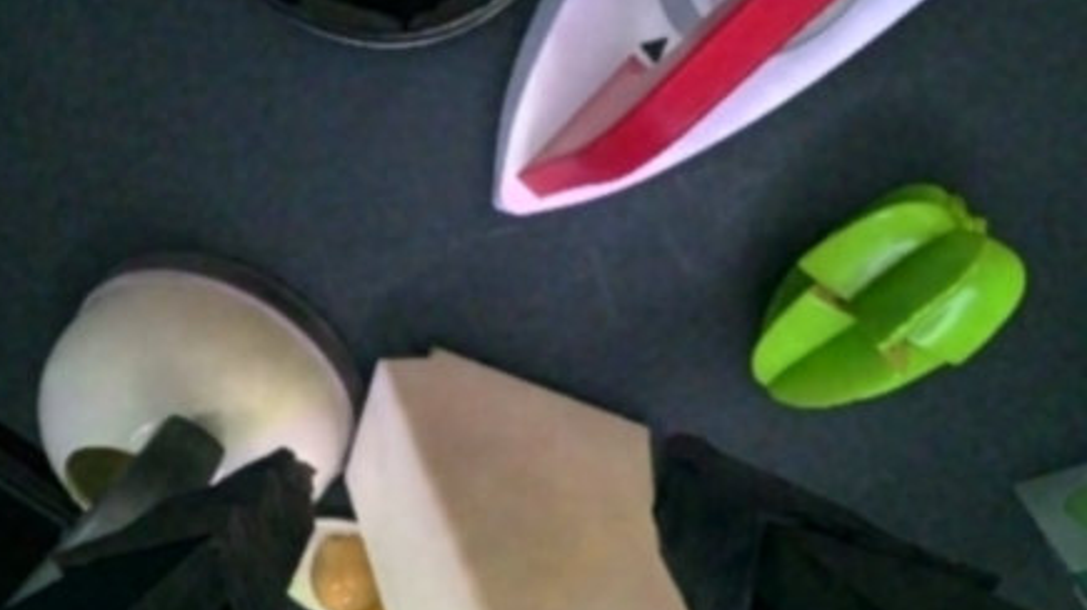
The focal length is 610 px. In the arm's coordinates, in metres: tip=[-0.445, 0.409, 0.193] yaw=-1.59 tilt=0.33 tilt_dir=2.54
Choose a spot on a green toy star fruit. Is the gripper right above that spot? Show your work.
Green toy star fruit: pixel (903, 323)
Where the gripper would land: (541, 209)
Error right in the image ≈ 0.092 m
Error up in the image ≈ -0.011 m
Image right, in the arm's axes = (cos(yaw), sin(yaw)) = (cos(-1.59), sin(-1.59)) = (-0.019, -1.000)
Image up, in the arm's axes = (-sin(yaw), cos(yaw)) = (1.000, -0.019)
Move = error right · image right + error up · image up = 0.092 · (-0.019, -1.000) + (-0.011) · (1.000, -0.019) = (-0.013, -0.092) m
Target = tip + move = (-0.445, 0.409) + (-0.013, -0.092) = (-0.458, 0.317) m
Distance to move = √((-0.013)² + (-0.092)²) = 0.093 m
Lined up (within 0.02 m)? 0.093 ≥ 0.02, so no
